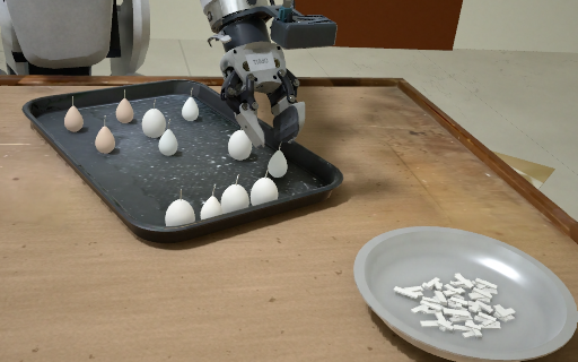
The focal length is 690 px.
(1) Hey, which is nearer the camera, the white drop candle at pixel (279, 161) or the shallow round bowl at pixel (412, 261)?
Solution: the shallow round bowl
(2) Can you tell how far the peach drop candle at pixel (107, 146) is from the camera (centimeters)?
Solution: 88.6 cm
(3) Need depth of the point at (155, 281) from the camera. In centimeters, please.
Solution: 67.0 cm
